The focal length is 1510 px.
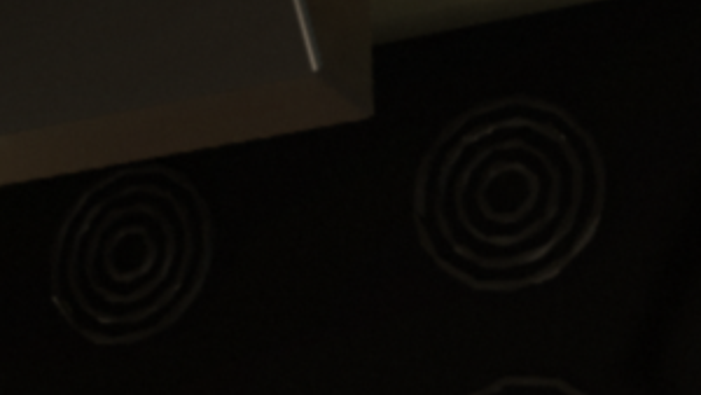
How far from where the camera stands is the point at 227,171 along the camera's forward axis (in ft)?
4.751

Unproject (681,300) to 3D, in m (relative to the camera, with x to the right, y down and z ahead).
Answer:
(0.270, 0.084, 1.227)

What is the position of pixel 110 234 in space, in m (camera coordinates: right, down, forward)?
(-0.229, 0.035, 1.477)

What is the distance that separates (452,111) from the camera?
1366mm

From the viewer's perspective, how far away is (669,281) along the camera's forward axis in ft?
4.053

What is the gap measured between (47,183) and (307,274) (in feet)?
1.031

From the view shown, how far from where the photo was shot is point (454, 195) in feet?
4.398

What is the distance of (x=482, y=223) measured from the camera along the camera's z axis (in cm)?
132.1

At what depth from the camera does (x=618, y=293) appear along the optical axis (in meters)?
1.251

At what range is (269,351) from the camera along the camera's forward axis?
137.4cm

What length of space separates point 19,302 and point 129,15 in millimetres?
1101

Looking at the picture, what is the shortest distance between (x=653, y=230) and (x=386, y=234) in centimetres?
24.4

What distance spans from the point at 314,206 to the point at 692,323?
0.371 metres

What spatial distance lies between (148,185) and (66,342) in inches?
6.53

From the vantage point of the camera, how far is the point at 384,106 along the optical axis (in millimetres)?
1397

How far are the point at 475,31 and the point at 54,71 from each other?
0.948 m

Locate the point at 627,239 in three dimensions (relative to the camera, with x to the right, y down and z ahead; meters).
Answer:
(0.232, 0.036, 1.261)

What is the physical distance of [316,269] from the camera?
1.378 m
